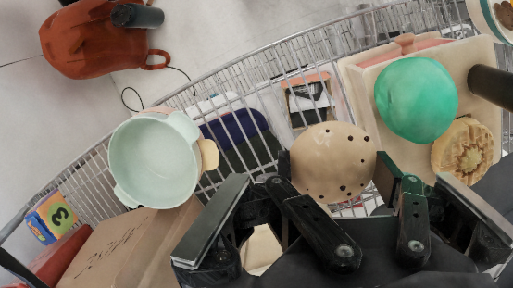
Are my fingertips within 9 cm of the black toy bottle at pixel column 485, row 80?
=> nope
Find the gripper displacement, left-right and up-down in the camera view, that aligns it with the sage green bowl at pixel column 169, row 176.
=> 18.7 cm left, 8.6 cm down
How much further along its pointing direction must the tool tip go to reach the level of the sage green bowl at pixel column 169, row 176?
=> 12.9 cm
